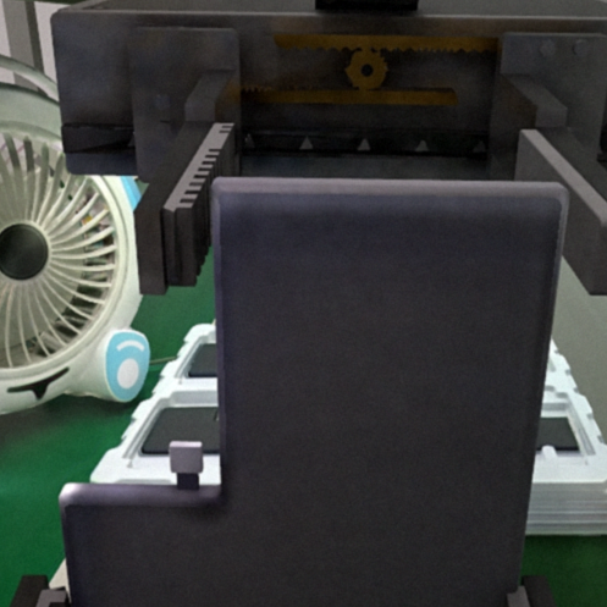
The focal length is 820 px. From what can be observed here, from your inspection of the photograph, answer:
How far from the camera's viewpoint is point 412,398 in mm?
109

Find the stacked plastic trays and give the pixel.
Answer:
(553, 528)

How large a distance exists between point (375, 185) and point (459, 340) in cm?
2.3

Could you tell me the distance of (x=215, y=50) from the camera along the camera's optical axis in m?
0.193

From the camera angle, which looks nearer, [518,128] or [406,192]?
[406,192]

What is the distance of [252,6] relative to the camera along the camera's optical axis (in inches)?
8.68

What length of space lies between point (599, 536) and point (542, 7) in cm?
34.4

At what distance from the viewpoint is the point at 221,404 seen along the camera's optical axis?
0.363ft

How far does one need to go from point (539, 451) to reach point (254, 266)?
1.495ft

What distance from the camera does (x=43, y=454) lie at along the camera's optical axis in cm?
62.1

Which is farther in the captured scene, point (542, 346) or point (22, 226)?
point (22, 226)

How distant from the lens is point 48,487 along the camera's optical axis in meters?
0.574

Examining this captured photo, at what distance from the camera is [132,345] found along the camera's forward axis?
68.4cm

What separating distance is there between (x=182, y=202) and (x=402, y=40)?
10.3cm

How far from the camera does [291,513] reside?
117 mm

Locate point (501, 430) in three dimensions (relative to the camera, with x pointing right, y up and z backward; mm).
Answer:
(27, -17, -111)

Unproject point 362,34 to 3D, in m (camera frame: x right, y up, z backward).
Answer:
(0.014, 0.066, -0.198)
